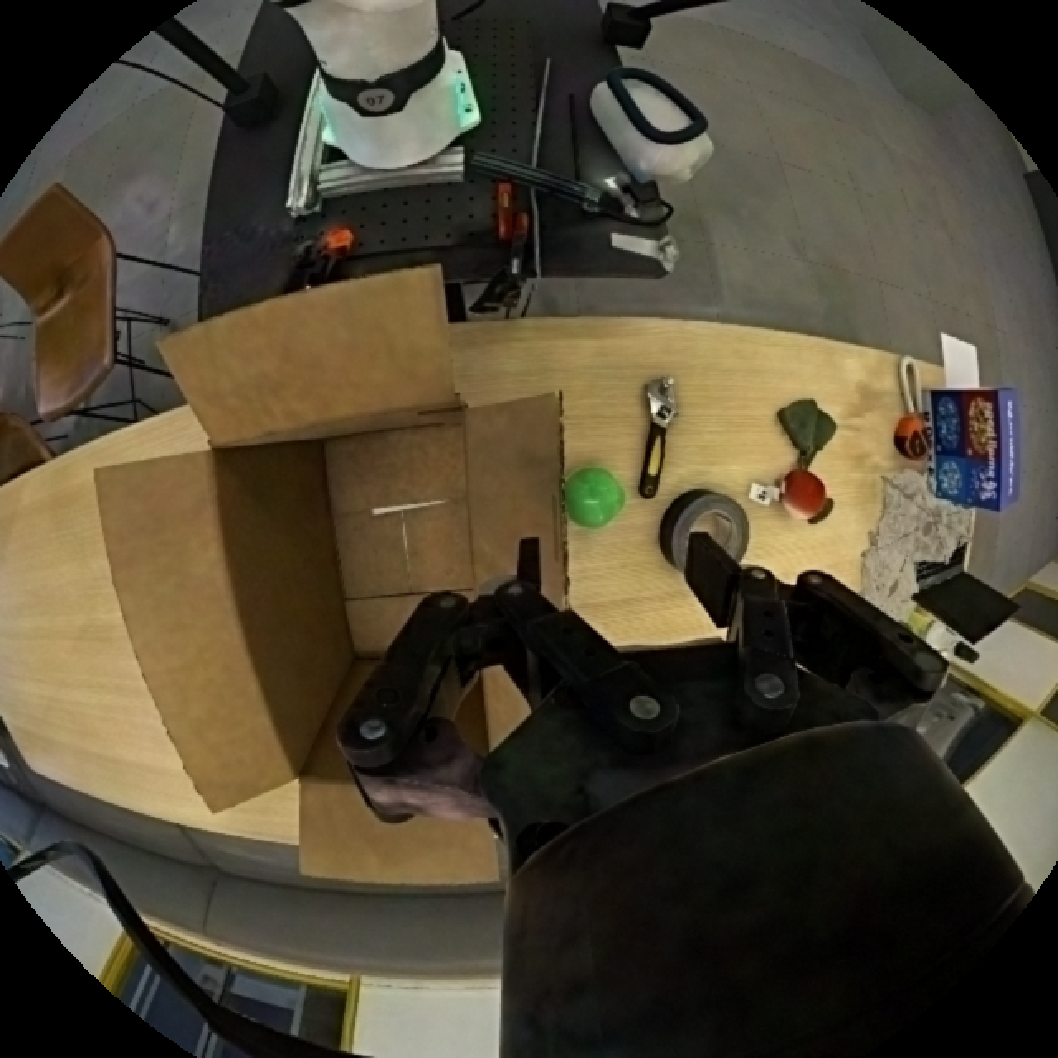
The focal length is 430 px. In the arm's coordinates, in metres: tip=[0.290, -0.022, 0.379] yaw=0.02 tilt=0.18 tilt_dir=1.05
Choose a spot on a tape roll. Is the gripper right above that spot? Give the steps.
Tape roll: at (680, 531)
Where the gripper would land: (524, 470)
Gap right in the image ≈ 0.200 m
Gap up in the image ≈ -0.084 m
Image right, in the arm's axes = (cos(yaw), sin(yaw)) = (cos(0.02), sin(0.02)) = (1.000, 0.020)
Image up, in the arm's axes = (-sin(yaw), cos(yaw)) = (-0.020, 1.000)
Move = gap right · image right + gap up · image up = 0.200 · (1.000, 0.020) + (-0.084) · (-0.020, 1.000) = (0.202, -0.080) m
New position = tip + move = (0.290, -0.022) + (0.202, -0.080) = (0.492, -0.102) m
Length of the move = √(0.202² + (-0.080)²) = 0.217 m
Lined up (within 0.02 m)? 0.217 ≥ 0.02, so no
